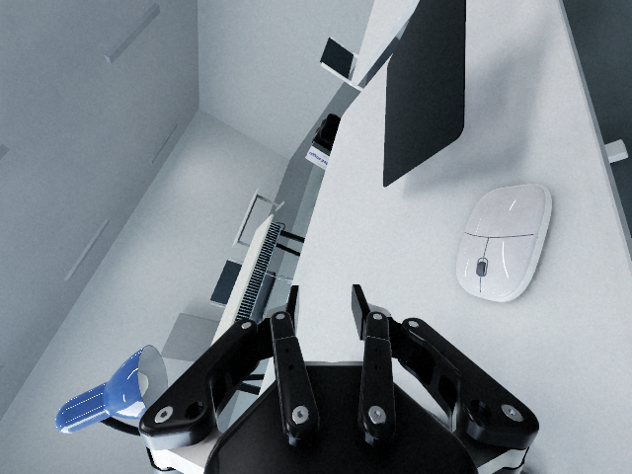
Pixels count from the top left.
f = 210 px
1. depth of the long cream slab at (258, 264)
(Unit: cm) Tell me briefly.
It's roughly 141.3 cm from the lens.
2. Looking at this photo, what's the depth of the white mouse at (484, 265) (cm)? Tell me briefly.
Approximately 19.2 cm.
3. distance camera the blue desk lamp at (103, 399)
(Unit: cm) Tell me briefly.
Somewhere near 33.4 cm.
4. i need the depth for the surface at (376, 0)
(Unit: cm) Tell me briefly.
124.2 cm, roughly.
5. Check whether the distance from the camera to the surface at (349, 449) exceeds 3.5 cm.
Yep.
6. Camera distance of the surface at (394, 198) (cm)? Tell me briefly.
The depth is 37.6 cm.
